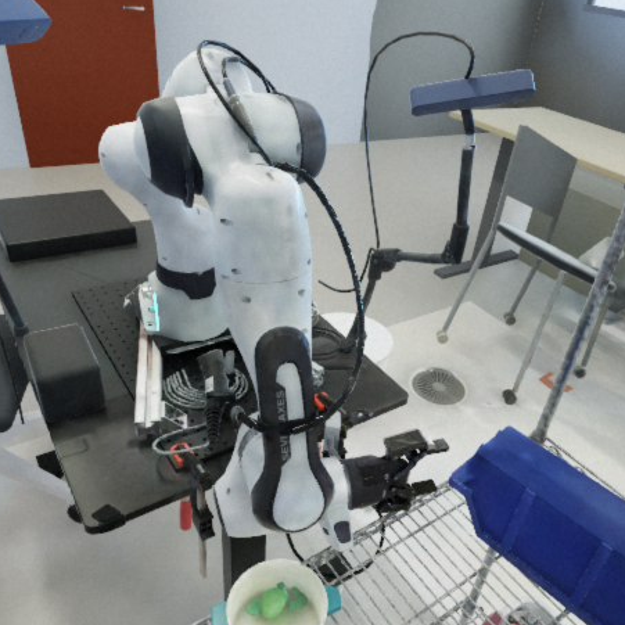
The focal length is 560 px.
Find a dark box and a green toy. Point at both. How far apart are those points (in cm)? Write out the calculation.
Dark box: pixel (72, 369), depth: about 90.4 cm
Green toy: pixel (273, 604), depth: about 71.5 cm
Offset across the image: about 45.9 cm
Depth offset = 90.4 - 71.5 = 18.9 cm
Total distance = sqrt(offset across the image^2 + depth offset^2) = sqrt(45.9^2 + 18.9^2) = 49.6 cm
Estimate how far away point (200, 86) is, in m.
0.654
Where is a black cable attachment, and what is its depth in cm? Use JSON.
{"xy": [219, 388], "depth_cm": 95.4}
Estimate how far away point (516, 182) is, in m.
2.198
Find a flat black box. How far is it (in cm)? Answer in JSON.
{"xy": [93, 211], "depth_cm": 152.1}
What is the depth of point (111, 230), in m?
1.441
